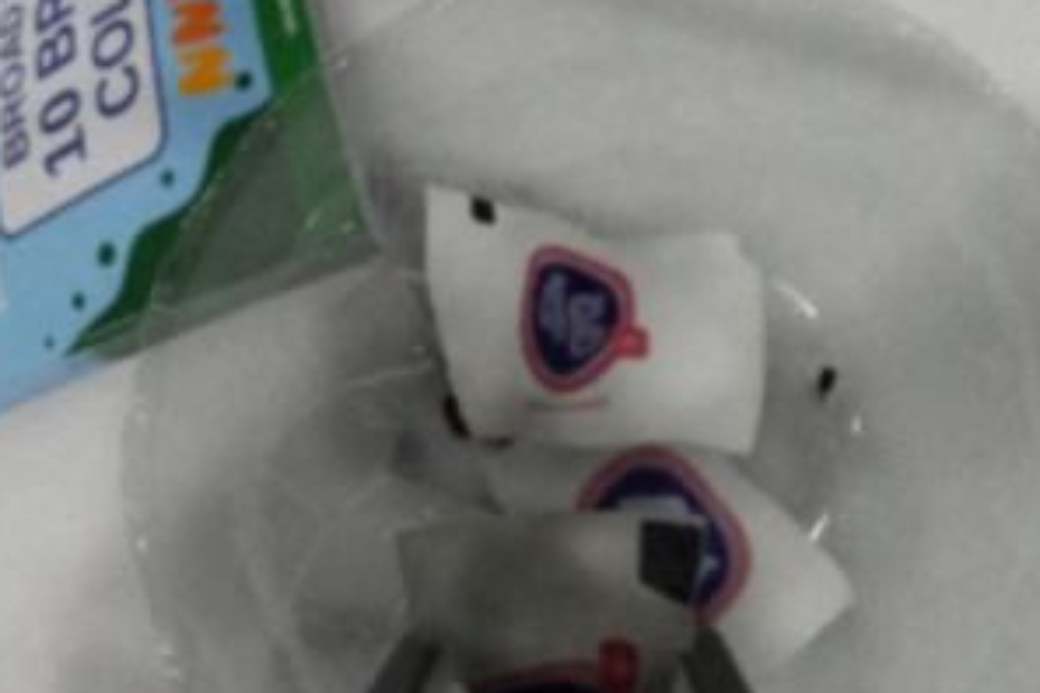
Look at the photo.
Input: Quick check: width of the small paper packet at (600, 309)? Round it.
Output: 5 cm.
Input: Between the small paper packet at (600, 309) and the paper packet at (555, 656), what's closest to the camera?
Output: The paper packet.
